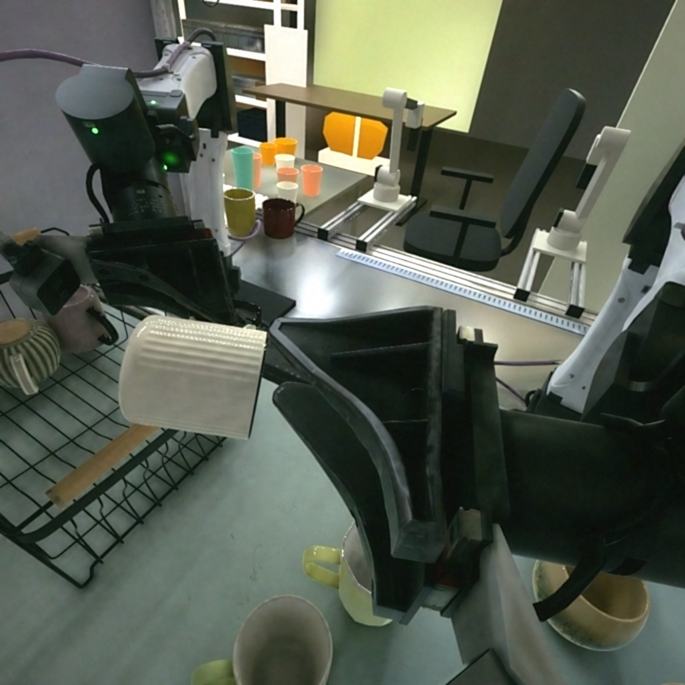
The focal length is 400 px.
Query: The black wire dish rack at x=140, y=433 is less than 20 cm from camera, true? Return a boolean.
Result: False
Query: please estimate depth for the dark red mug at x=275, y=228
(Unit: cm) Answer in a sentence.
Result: Along the camera's viewing axis, the dark red mug at x=275, y=228 is 109.0 cm out.
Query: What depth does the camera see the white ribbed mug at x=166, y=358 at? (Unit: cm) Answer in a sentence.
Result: The distance from the camera to the white ribbed mug at x=166, y=358 is 28.4 cm.
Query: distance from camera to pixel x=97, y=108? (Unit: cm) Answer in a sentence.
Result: The camera is separated from pixel x=97, y=108 by 31.0 cm.
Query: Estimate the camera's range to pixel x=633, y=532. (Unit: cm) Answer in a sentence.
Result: Looking through the camera, pixel x=633, y=532 is about 13.4 cm away.
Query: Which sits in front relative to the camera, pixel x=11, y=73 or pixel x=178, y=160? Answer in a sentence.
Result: Of pixel x=11, y=73 and pixel x=178, y=160, the camera is closer to pixel x=178, y=160.
